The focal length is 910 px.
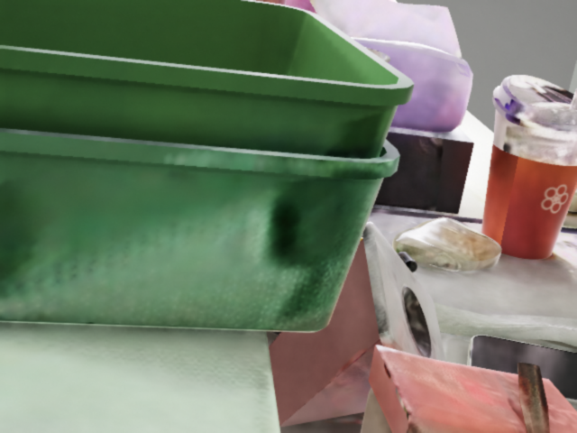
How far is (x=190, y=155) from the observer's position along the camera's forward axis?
250mm

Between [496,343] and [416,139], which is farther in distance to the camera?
[416,139]

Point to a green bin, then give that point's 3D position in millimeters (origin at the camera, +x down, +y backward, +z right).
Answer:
(142, 223), at (2, -261, -42)

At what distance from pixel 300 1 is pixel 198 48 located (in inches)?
33.38

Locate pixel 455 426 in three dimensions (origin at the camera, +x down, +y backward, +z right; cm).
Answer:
(9.1, -39.3, 7.2)

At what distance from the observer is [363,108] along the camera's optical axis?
260mm

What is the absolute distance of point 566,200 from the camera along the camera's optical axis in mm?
791

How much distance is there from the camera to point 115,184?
0.831 feet

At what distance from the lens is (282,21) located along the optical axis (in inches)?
15.42

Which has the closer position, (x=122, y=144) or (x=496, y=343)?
(x=122, y=144)

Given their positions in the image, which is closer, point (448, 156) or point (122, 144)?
point (122, 144)

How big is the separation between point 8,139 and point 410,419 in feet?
0.73

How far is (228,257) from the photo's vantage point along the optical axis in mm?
273

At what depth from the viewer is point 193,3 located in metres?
0.38

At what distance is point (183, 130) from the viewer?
253mm

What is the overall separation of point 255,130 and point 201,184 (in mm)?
22

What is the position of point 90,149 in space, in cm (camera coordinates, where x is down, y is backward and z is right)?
(-1.8, -24.4, -5.3)
